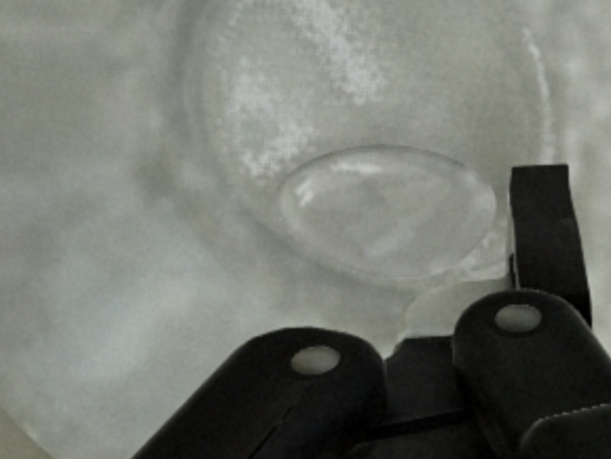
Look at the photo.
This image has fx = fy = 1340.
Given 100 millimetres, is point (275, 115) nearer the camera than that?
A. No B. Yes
A
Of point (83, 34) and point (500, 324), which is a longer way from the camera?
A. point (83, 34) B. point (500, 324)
A
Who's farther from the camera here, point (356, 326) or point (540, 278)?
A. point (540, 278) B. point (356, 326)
B
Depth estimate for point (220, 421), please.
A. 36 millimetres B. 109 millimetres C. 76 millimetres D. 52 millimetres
B
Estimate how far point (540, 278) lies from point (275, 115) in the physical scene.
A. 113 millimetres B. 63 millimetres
A
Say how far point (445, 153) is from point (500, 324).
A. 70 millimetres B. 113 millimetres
B
